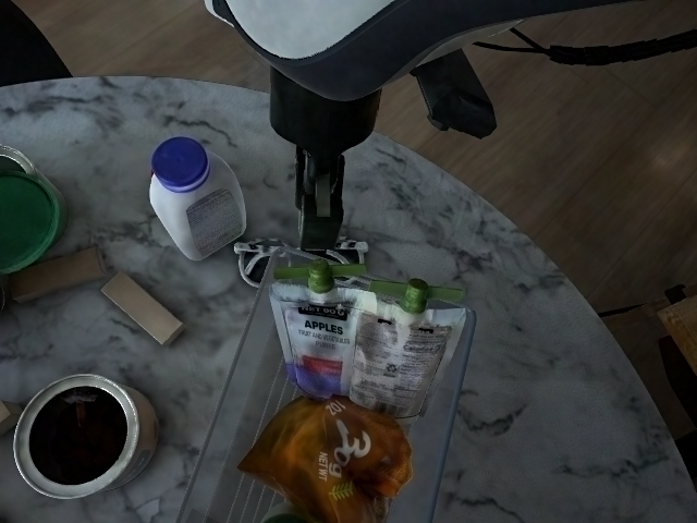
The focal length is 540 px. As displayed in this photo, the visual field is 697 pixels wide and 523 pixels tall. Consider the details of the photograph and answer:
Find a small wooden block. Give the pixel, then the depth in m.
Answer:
[37,278], 0.468 m

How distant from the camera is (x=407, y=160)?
55.2 centimetres

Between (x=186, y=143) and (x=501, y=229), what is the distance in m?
0.31

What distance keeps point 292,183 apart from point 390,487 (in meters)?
0.30

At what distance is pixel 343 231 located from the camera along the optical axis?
0.52 metres

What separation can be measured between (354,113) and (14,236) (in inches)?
11.38

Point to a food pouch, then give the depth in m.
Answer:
[408, 367], 0.393 m

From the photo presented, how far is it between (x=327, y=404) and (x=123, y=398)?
15.1cm

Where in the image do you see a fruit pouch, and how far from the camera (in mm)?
[315,343], 409 mm

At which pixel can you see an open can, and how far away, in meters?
(108, 448), 0.424 meters

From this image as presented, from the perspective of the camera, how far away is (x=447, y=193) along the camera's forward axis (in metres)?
0.54

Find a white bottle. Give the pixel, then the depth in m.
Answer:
(186,221), 0.416 m

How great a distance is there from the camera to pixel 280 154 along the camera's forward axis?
543 mm

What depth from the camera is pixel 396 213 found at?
0.53m

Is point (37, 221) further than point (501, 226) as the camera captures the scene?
No

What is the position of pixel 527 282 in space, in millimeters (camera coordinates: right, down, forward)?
(173, 20, 517)

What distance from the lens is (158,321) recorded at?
46.3 centimetres

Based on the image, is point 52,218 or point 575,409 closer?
point 52,218

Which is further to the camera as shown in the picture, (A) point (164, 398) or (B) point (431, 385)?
(A) point (164, 398)

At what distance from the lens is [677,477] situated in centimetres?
46.7

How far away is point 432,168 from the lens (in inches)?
21.70

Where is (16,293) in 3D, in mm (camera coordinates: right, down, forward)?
(-286, 28, 462)
